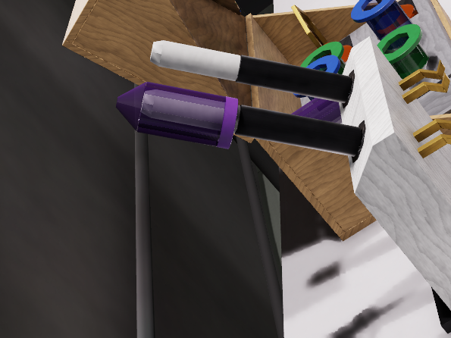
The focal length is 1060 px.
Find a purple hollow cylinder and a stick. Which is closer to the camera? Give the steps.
Purple hollow cylinder: at (161, 100), depth ≈ 58.0 cm
Stick: at (169, 54), depth ≈ 64.2 cm
Compare the depths: 58.0 < 64.2
Closer to the camera: purple hollow cylinder
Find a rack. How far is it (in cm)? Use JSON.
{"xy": [442, 231], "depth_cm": 60.4}
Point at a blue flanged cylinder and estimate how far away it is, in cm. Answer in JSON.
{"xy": [383, 10], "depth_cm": 83.0}
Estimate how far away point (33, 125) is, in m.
1.511
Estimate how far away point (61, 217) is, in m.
1.396
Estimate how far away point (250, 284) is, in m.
1.930
